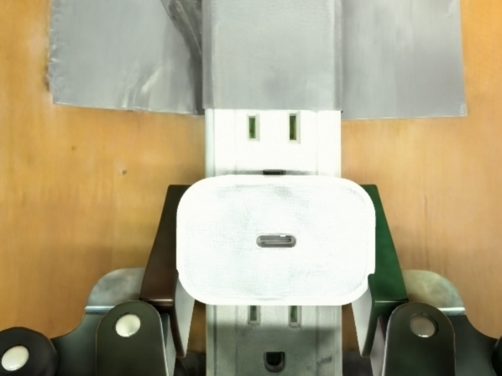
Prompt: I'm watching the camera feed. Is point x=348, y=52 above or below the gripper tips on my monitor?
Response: above

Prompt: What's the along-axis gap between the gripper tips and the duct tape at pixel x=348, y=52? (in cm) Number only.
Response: 6.9

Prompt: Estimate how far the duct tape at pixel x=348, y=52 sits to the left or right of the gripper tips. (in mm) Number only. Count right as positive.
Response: +28

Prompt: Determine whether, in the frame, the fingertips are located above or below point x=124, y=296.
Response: above

